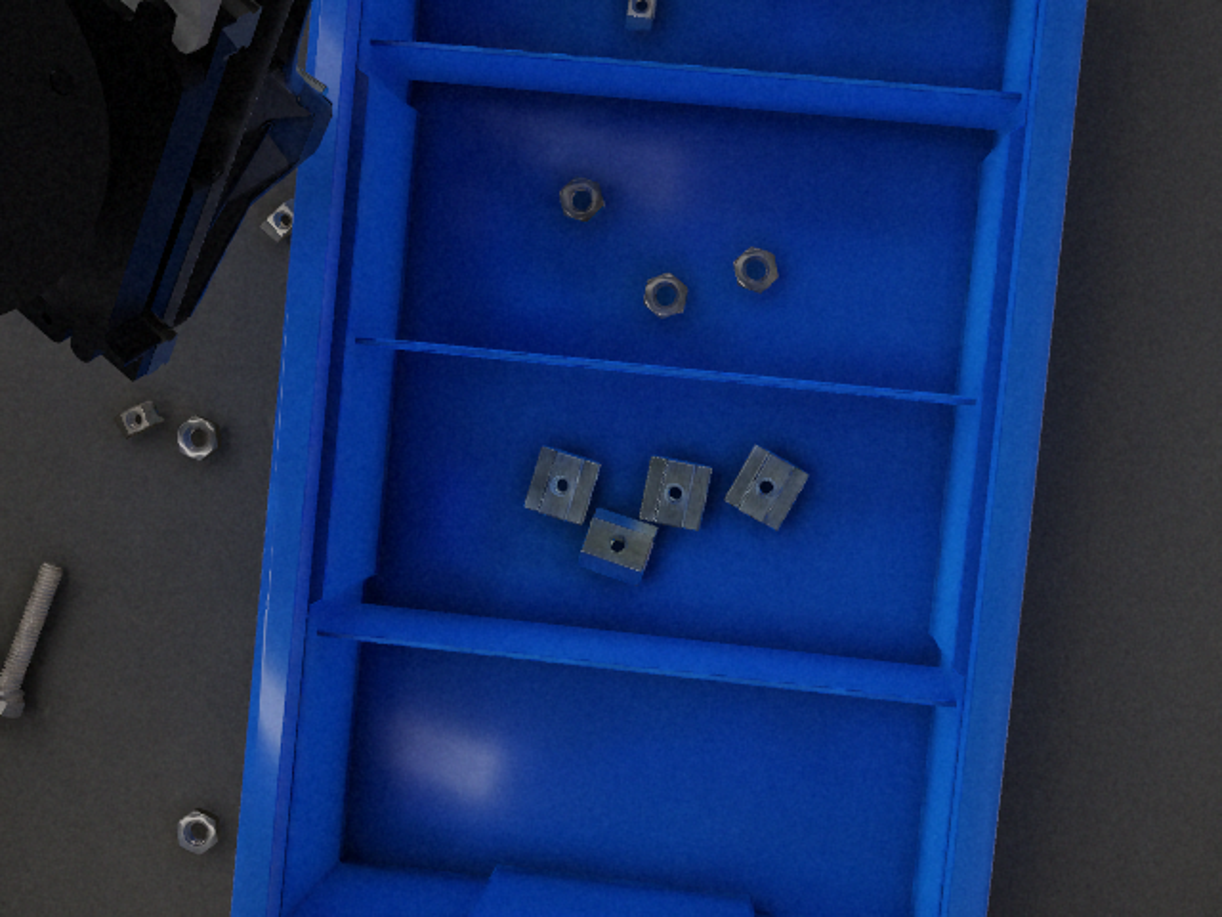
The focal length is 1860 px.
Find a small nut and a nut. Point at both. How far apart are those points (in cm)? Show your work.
Small nut: pixel (577, 499), depth ≈ 56.5 cm
Nut: pixel (764, 503), depth ≈ 55.8 cm
Gap across the image ≈ 5.6 cm
Depth gap = 56.5 - 55.8 = 0.7 cm
Total distance = √(gap across the image² + depth gap²) = √(5.6² + 0.7²) = 5.6 cm
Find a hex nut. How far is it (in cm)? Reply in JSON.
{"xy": [575, 182], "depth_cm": 56.3}
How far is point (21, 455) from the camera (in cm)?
59.4
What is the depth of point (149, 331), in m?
0.362
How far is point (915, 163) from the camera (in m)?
0.559
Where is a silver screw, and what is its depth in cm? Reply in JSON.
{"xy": [16, 703], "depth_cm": 58.8}
